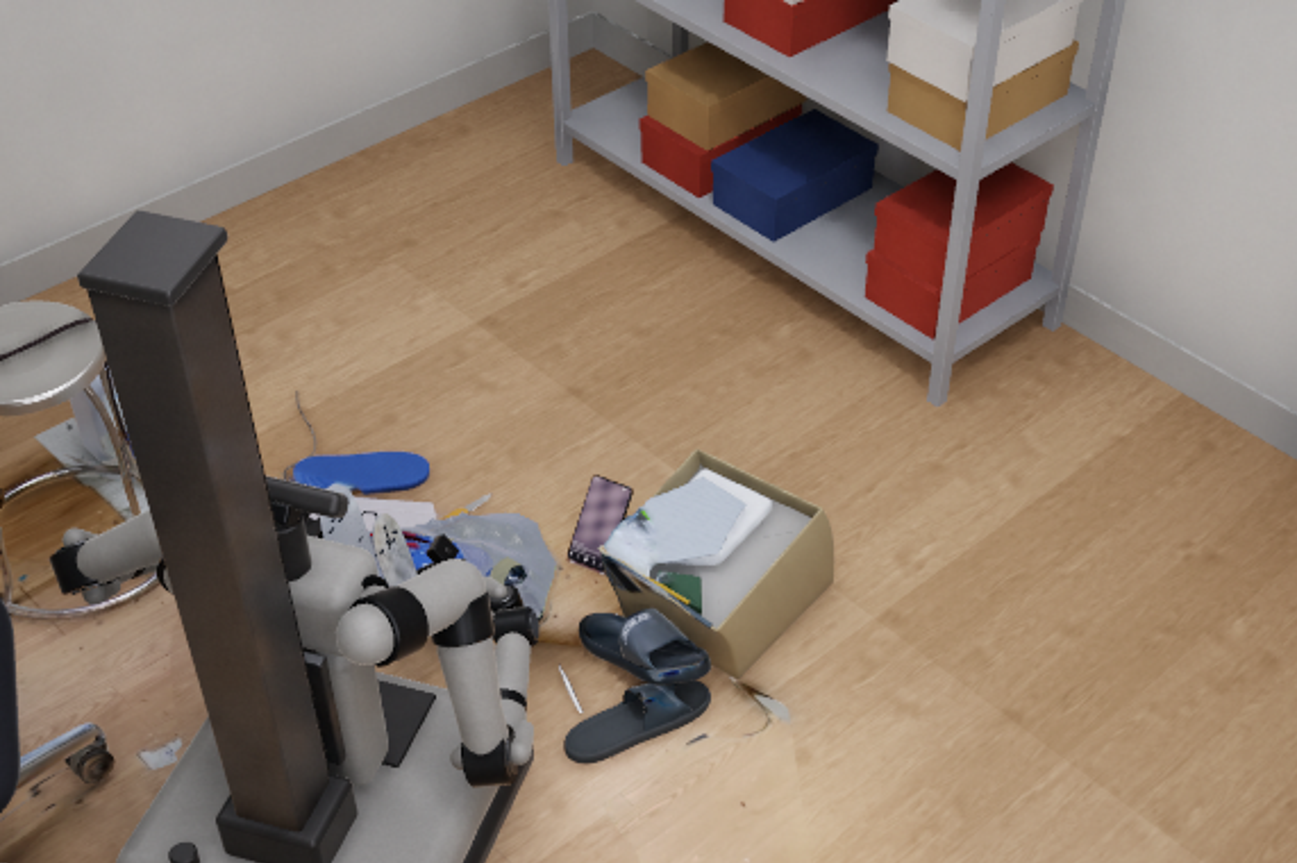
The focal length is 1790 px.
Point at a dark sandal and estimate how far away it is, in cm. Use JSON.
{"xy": [630, 716], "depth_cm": 300.8}
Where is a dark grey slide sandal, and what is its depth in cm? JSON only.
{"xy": [678, 659], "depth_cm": 300.4}
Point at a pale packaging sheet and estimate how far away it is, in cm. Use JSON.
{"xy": [707, 518], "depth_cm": 309.0}
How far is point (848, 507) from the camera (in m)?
3.41
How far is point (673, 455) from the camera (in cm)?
350.2
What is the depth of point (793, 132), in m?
3.91
